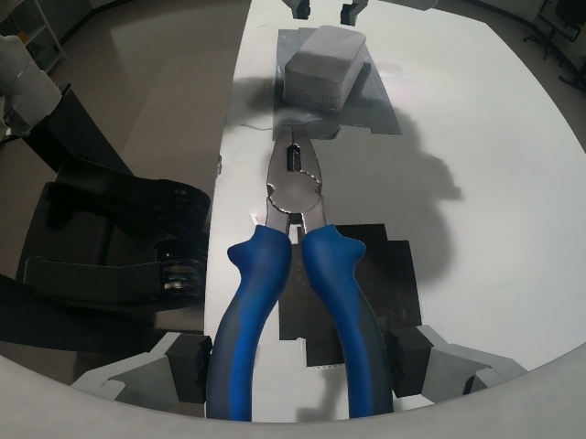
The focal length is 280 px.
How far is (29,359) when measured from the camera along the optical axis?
0.808 metres

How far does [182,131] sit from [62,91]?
2.811 feet

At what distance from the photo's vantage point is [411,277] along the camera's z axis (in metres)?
0.263

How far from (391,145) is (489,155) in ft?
0.536

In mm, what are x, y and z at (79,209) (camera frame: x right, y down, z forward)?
(-650, -29, 677)

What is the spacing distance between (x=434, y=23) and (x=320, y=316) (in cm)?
74.3

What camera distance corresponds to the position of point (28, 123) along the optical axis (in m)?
0.439

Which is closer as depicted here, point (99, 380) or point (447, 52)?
point (99, 380)

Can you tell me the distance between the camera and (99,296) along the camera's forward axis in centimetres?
46.1

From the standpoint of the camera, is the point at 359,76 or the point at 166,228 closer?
the point at 359,76

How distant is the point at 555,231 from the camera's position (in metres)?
0.280

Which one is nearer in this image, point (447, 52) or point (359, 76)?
point (359, 76)

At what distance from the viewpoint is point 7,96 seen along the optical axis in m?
0.365

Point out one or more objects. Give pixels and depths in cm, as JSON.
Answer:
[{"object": "blue pliers", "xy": [231, 388], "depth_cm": 6.7}, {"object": "grey container", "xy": [329, 46], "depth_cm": 35.0}]

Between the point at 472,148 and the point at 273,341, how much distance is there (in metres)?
0.365

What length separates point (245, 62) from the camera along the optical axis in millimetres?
424

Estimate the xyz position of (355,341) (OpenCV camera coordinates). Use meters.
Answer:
(0.018, 0.036, 0.075)

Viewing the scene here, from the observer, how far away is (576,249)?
0.873 feet
